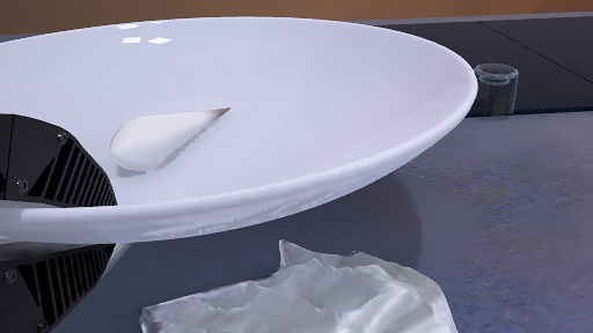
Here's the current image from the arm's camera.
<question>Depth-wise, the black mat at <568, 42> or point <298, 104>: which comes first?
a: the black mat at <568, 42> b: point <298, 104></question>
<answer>b</answer>
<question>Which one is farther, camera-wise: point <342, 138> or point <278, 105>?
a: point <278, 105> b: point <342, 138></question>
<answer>a</answer>
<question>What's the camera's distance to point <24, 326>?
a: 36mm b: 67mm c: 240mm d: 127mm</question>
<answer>d</answer>
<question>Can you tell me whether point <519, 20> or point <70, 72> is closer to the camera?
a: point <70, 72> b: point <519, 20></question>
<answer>a</answer>
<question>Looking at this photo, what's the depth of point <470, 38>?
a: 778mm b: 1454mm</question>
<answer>a</answer>
